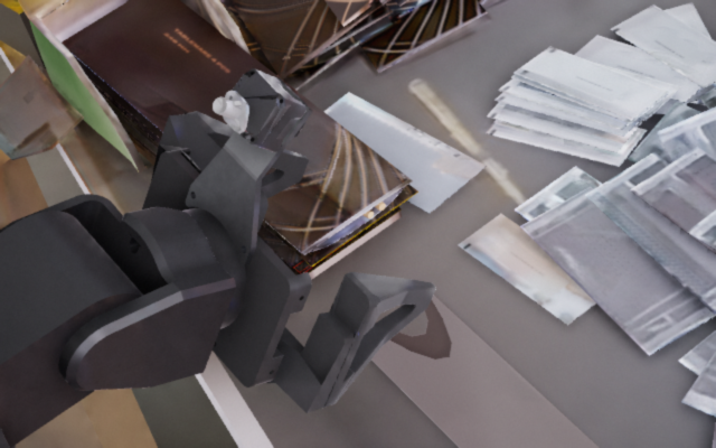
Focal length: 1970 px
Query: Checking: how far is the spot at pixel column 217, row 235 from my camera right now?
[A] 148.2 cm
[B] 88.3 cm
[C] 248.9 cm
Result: B
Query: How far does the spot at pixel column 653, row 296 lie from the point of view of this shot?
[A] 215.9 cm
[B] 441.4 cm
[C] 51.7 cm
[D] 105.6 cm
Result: D
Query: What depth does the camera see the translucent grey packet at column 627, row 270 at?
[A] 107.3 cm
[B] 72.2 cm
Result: A
